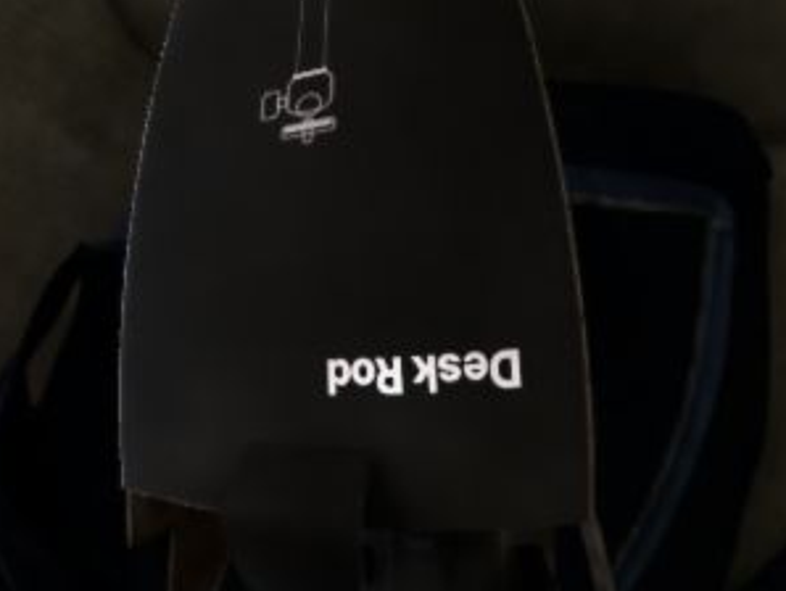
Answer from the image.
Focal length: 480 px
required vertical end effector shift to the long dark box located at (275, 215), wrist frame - 2.9 in up.
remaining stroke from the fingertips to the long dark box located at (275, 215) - 0.4 in.
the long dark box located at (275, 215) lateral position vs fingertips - 0.7 in to the left.
